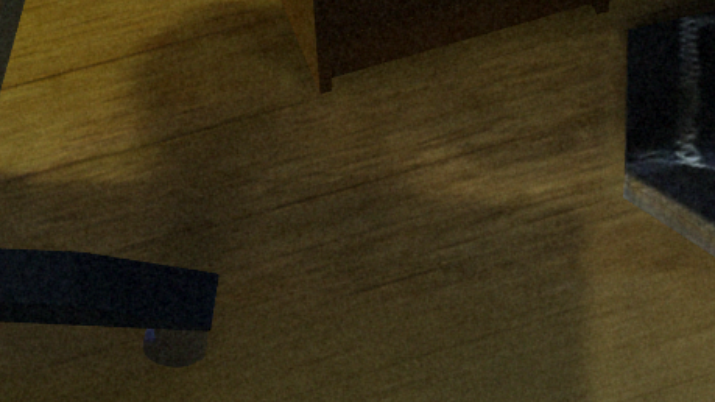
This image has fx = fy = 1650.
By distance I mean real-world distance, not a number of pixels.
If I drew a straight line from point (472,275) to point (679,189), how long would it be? 0.8 feet
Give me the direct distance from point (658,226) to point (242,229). 1.5 feet
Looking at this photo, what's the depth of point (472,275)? 5.8 feet
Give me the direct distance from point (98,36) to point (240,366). 1.6 feet
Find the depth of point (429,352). 5.6 feet
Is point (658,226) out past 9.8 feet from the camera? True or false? False
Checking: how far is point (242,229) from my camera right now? 5.9 feet
